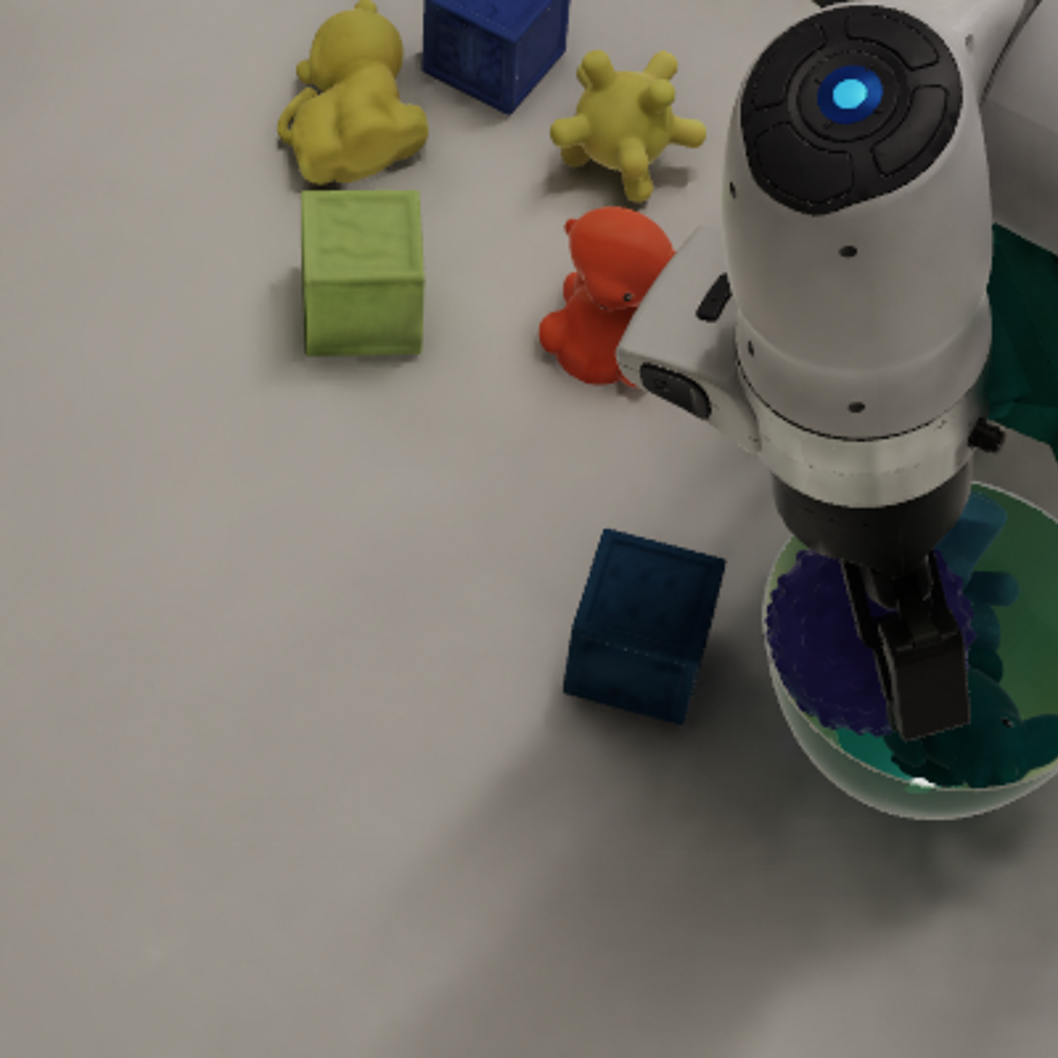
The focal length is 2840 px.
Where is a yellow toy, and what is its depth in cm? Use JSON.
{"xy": [326, 130], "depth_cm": 135.3}
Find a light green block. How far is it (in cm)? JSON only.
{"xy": [361, 292], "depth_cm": 127.6}
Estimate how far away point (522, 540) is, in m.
1.266
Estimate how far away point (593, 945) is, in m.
1.161
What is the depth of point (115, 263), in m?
1.332
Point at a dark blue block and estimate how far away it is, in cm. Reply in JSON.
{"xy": [630, 591], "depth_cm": 119.4}
